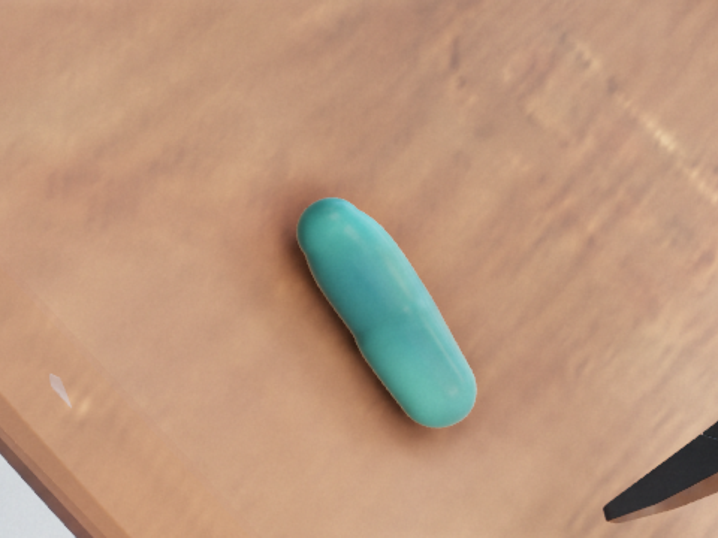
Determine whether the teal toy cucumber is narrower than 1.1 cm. Nope.
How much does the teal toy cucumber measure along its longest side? The longest measurement of the teal toy cucumber is around 7.1 cm.
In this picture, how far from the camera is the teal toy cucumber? As far as I can tell, the teal toy cucumber is 88.5 cm from the camera.
